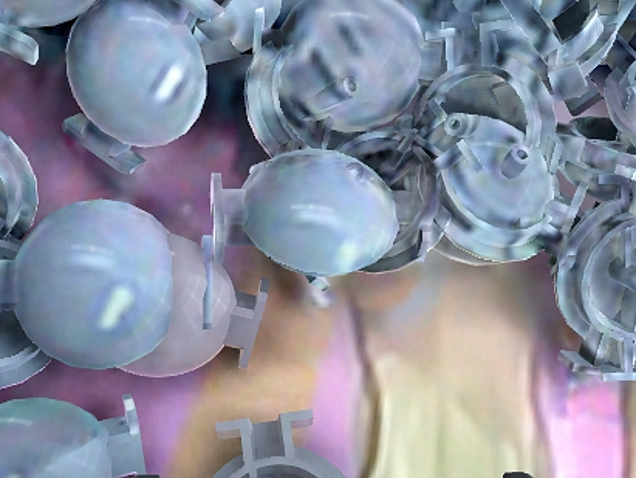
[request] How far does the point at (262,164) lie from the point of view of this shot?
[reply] About 14.3 cm.
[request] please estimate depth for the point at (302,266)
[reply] About 13.4 cm.
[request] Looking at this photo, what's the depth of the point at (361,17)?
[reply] About 14.6 cm.
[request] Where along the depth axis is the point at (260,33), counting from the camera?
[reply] About 15.1 cm.
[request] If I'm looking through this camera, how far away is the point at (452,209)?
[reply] About 14.1 cm.
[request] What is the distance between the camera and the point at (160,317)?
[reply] About 13.6 cm.
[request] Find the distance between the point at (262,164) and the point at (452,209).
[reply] About 3.0 cm.
